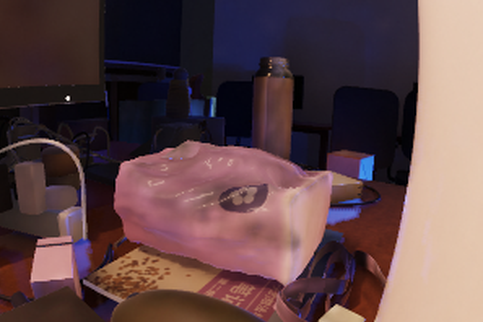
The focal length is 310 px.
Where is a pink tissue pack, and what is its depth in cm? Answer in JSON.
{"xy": [189, 215], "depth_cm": 18.5}
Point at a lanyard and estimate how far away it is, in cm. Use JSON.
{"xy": [319, 285], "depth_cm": 17.8}
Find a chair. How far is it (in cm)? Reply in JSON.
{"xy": [356, 119], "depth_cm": 176.4}
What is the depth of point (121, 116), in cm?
111.7
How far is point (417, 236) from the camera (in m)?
0.059
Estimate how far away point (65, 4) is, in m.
0.227
